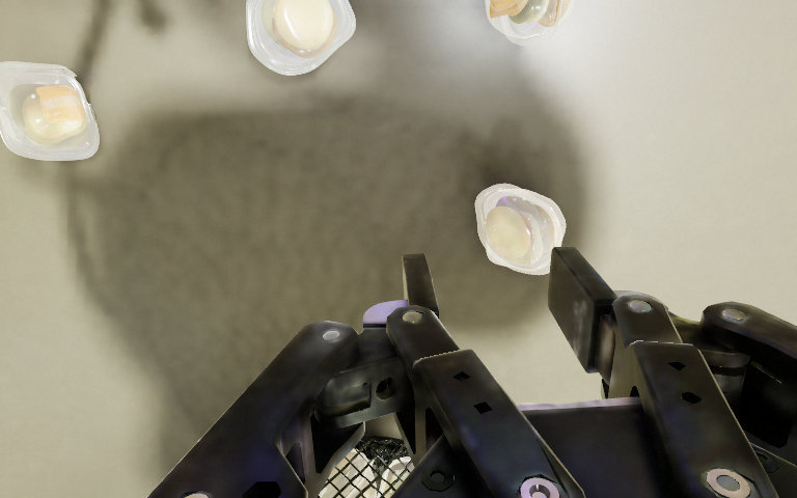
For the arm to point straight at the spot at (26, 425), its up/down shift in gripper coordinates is 13.3 cm down.
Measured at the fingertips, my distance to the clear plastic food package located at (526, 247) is 7.5 cm.
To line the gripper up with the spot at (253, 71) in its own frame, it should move 9.0 cm left and 5.6 cm up.
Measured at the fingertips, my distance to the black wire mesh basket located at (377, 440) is 16.8 cm.
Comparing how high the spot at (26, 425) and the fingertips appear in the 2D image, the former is lower.
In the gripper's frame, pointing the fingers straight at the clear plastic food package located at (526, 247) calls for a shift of 3.2 cm right and 1.7 cm down.
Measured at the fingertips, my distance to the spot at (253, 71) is 15.0 cm.
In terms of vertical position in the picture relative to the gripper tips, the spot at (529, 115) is further up.
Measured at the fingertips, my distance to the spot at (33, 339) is 25.2 cm.
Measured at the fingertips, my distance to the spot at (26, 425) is 28.5 cm.
